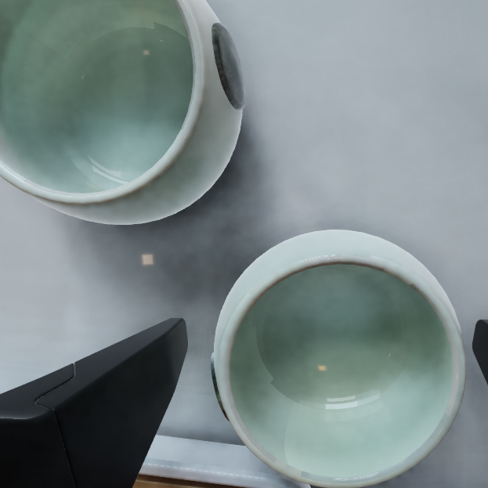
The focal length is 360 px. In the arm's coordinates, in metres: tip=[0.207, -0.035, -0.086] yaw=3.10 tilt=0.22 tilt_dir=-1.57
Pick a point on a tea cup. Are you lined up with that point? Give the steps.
Tea cup: pixel (357, 355)
Where the gripper would land: (326, 325)
Gap right in the image ~ 0.009 m
Gap up in the image ~ -0.011 m
Image right, in the arm's axes = (cos(yaw), sin(yaw)) = (cos(3.10), sin(3.10)) = (-0.999, 0.042)
Image up, in the arm's axes = (-sin(yaw), cos(yaw)) = (-0.042, -0.999)
Move = gap right * image right + gap up * image up = 0.009 * (-0.999, 0.042) + (-0.011) * (-0.042, -0.999) = (-0.009, 0.011) m
New position = tip + move = (0.207, -0.035) + (-0.009, 0.011) = (0.198, -0.024) m
Length of the move = sqrt((-0.009)**2 + 0.011**2) = 0.014 m
Lined up (within 0.02 m)? 0.014 < 0.02, so yes
